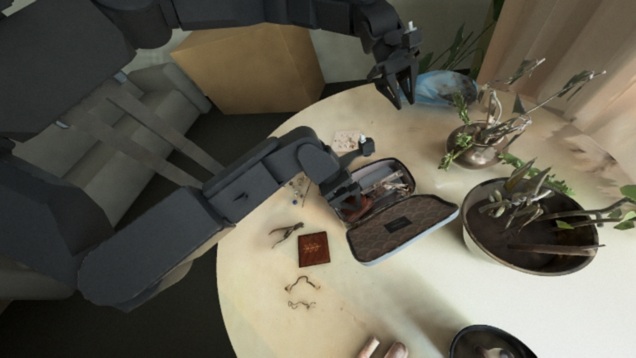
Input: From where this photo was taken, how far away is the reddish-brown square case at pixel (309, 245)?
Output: 0.48m
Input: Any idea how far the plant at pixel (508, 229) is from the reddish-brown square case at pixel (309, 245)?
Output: 0.37m
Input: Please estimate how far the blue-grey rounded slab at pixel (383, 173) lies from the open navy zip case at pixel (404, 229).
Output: 0.19m
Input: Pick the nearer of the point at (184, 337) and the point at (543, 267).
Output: the point at (543, 267)
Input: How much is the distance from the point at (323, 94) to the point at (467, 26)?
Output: 1.15m
